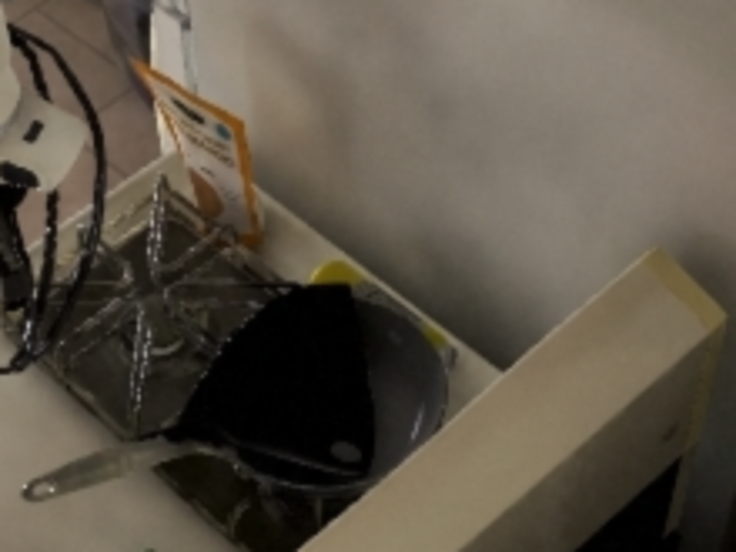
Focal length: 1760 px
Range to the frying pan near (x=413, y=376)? Approximately 1.5m.
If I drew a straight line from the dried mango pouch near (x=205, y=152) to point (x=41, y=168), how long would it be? Approximately 0.3m.
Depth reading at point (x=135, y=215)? Approximately 1.7m.
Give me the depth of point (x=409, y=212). Approximately 1.6m.
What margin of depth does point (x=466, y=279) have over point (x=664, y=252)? Approximately 0.3m.
